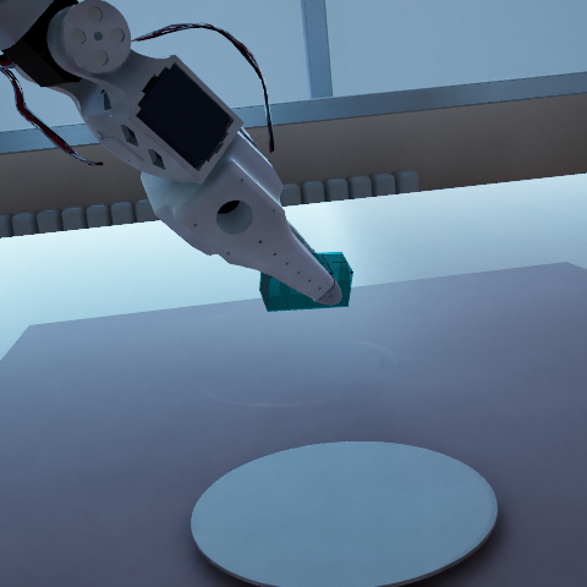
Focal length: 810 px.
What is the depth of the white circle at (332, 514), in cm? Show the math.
Real span ≈ 8.9 cm
Opposite edges: (192, 514), (497, 514)
Span in pixels = 497 − 192 = 305 px
Depth = focal length × real span ÷ span in pixels = 810 × 8.9 ÷ 305 = 23.6 cm
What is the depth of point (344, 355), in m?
0.390
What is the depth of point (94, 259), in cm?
74.7
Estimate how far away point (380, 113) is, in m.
1.790
